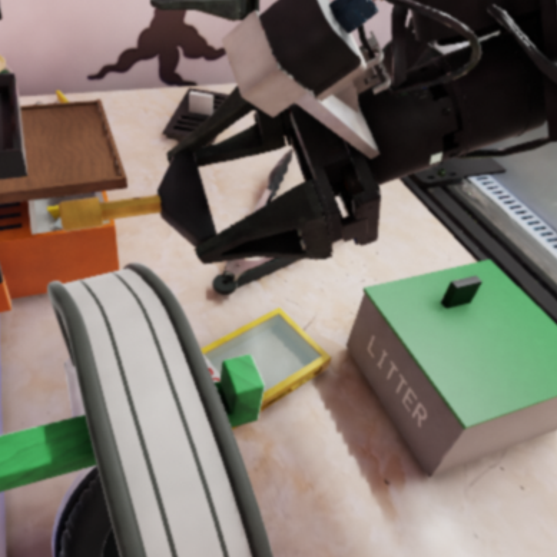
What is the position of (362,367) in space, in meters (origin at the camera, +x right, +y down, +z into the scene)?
(0.070, 0.075, 0.466)

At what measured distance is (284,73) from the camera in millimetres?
209

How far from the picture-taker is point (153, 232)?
0.565m

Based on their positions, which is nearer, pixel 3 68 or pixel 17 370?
pixel 17 370

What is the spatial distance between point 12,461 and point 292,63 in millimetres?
169

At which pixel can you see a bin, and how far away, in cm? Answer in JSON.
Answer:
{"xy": [473, 388], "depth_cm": 37.9}

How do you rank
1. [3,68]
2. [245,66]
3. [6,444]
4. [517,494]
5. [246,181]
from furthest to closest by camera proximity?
[246,181], [3,68], [517,494], [245,66], [6,444]

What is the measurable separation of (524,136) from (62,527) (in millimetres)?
833

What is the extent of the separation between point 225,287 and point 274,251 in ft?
0.656

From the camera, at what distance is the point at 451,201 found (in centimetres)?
68.4

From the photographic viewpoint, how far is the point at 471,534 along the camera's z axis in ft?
1.263

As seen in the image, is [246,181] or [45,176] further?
[246,181]

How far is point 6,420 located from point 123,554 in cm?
32.7

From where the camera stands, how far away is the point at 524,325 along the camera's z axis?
0.431m

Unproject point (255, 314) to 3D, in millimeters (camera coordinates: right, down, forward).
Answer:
(-25, 32, 502)

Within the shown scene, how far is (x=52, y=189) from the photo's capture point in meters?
0.408

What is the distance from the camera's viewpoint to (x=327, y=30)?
0.197 meters

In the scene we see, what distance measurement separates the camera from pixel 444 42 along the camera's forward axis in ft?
0.928
